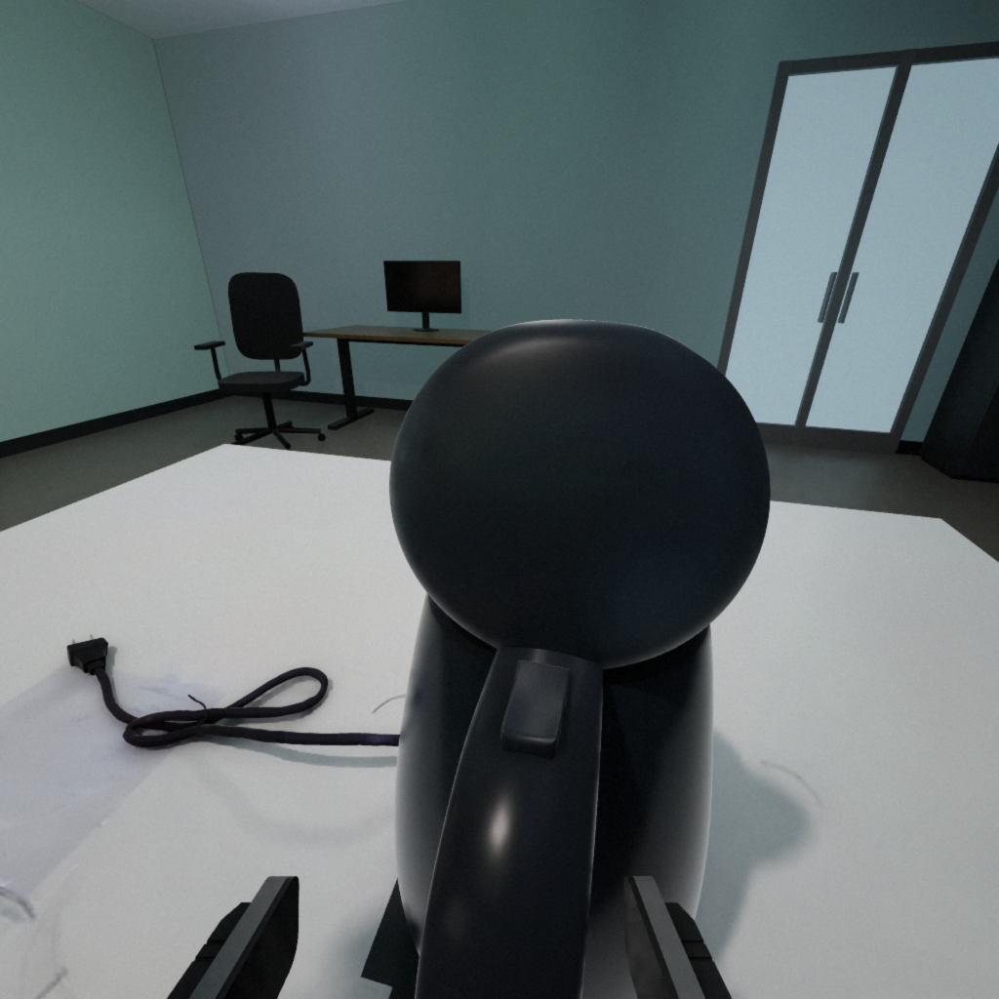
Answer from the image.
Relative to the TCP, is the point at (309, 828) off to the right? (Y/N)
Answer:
N
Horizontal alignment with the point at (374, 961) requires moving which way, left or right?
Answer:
left
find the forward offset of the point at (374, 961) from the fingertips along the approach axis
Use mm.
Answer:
120
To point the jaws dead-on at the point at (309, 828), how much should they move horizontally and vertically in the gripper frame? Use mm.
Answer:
left by 112 and down by 97
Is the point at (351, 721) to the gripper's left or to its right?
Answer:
left
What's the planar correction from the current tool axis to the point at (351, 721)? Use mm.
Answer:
left by 108 and down by 60
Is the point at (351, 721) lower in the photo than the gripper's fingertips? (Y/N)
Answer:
N
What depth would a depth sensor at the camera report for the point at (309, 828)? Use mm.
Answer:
300
